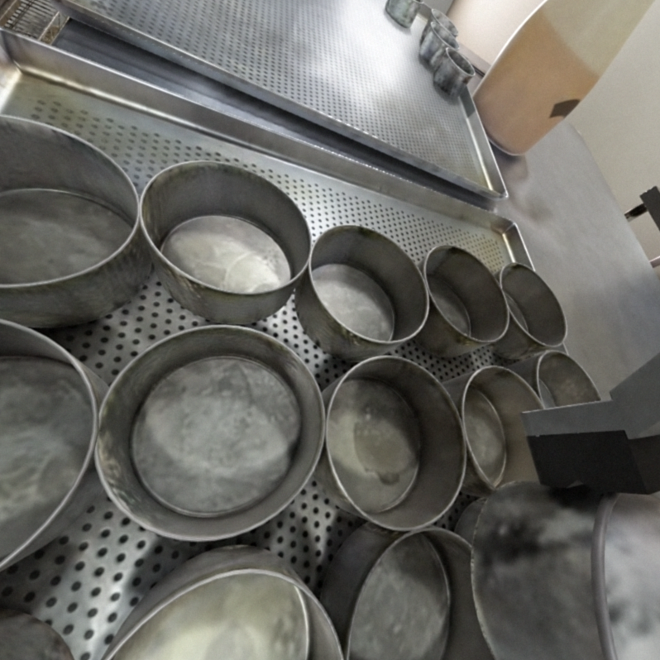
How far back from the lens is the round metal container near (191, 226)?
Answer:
About 14.0 centimeters
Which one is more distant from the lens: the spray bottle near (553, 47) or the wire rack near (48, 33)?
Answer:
The wire rack
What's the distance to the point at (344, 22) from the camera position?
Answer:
About 31.1 centimeters
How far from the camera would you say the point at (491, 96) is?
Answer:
About 32.9 centimeters
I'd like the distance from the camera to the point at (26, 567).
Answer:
About 7.4 centimeters
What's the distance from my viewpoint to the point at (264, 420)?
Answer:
About 11.3 centimeters
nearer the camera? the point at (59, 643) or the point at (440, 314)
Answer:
The point at (59, 643)
